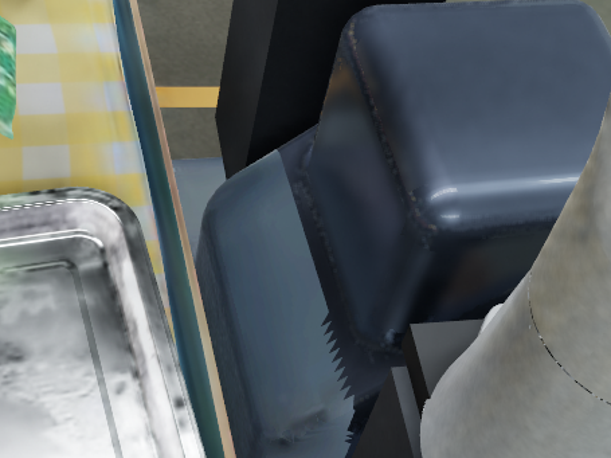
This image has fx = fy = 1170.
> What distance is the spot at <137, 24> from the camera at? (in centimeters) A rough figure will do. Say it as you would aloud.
Eighty-two centimetres
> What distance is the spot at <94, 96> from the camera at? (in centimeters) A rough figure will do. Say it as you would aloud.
Seventy-seven centimetres
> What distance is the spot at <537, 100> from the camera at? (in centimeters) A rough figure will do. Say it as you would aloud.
Seventy-nine centimetres
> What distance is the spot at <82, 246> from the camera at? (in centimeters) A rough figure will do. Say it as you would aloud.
Sixty-nine centimetres
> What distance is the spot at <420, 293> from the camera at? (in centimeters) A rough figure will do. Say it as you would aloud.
Seventy-eight centimetres
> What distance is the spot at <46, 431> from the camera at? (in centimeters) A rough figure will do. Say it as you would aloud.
Sixty-two centimetres
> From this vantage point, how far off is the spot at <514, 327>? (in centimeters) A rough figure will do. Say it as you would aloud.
Fifty-four centimetres
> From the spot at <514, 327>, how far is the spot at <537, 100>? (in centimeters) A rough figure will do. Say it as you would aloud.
Twenty-nine centimetres
